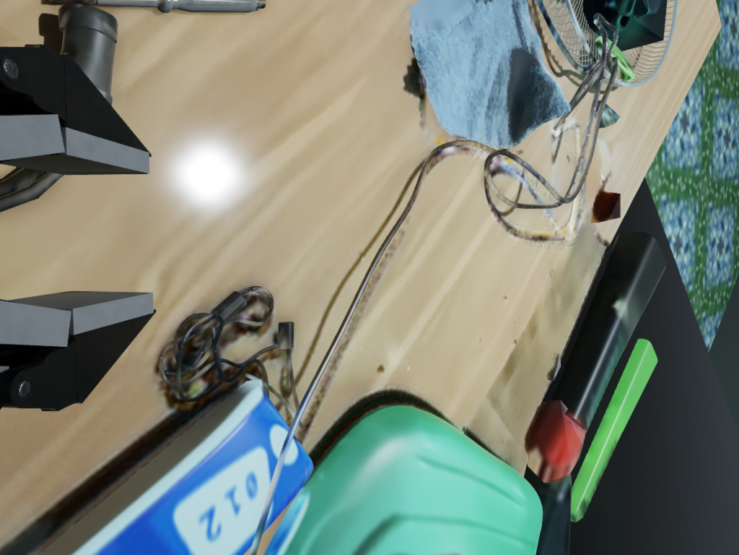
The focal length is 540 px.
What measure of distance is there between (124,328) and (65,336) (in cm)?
2.4

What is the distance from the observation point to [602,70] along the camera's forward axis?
1.979 ft

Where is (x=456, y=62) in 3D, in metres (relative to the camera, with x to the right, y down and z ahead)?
(0.083, -0.205, 0.513)

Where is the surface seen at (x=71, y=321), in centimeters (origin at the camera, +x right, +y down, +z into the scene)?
(-6.8, 1.0, 12.2)

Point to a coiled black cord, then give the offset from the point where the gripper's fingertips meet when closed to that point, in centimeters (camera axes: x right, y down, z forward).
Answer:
(234, 303), offset (-1.6, 3.1, 21.1)

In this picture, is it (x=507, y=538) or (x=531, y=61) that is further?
(x=531, y=61)

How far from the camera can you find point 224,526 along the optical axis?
13.72 inches

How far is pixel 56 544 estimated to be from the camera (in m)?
0.317

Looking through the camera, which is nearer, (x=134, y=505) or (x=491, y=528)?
(x=134, y=505)

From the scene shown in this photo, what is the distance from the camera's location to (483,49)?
53.2cm

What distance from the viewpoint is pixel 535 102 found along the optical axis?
55.7 cm

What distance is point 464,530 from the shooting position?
0.487 meters

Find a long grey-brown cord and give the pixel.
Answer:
(576, 171)

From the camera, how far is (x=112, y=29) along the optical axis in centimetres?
30.4

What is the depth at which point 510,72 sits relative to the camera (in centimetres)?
55.9

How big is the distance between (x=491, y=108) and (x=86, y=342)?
19.69 inches

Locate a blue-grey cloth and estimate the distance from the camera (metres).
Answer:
(496,40), 0.543 metres

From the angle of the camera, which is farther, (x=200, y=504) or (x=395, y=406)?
(x=395, y=406)

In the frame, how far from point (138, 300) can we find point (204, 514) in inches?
9.51

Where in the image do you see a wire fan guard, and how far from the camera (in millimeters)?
(572, 13), 575 millimeters
